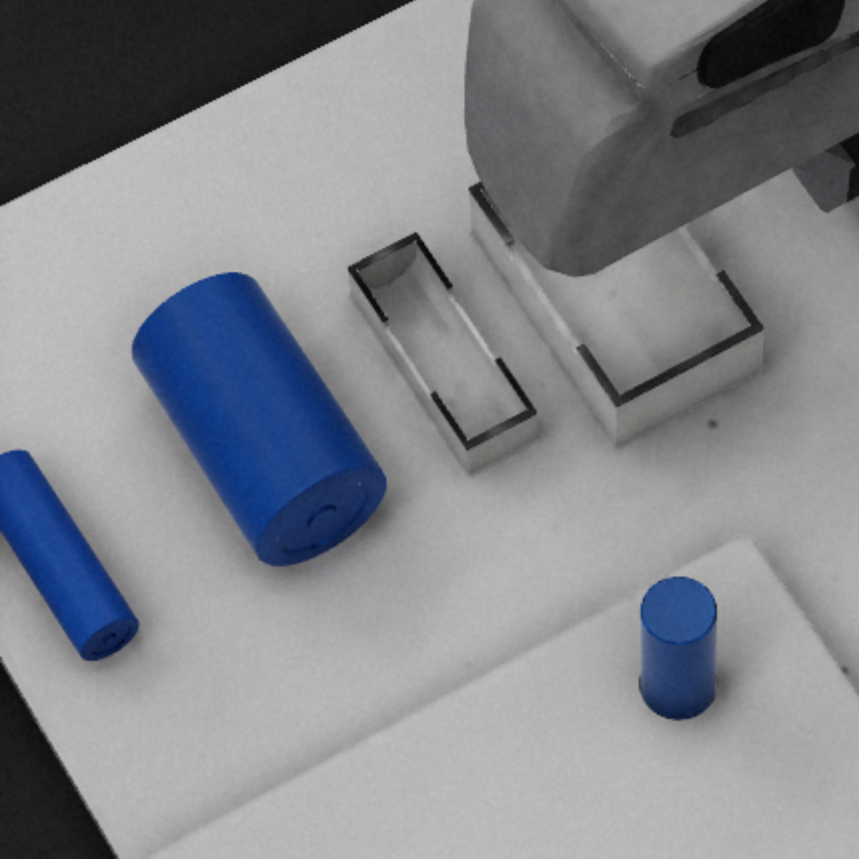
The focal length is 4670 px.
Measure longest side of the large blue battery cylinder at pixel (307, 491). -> around 6.6 centimetres
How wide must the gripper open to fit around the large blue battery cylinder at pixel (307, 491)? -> around 3.3 centimetres
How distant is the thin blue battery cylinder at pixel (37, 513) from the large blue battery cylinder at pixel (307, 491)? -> around 6.3 centimetres
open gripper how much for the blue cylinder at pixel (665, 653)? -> around 1.6 centimetres
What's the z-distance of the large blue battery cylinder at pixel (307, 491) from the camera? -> around 101.0 centimetres
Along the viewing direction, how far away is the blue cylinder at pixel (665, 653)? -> around 97.8 centimetres
